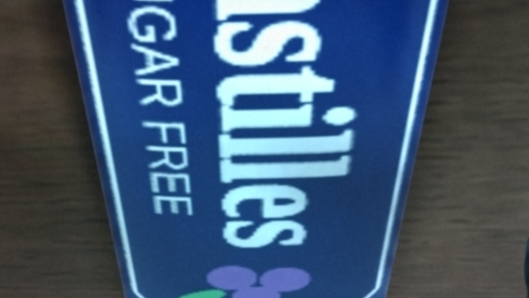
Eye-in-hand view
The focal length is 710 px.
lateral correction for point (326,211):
Right.
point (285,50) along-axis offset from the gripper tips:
0.009 meters.
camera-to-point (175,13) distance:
0.069 meters.
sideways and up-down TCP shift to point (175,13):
0.001 meters to the left / 0.022 meters up.
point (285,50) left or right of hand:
Right.
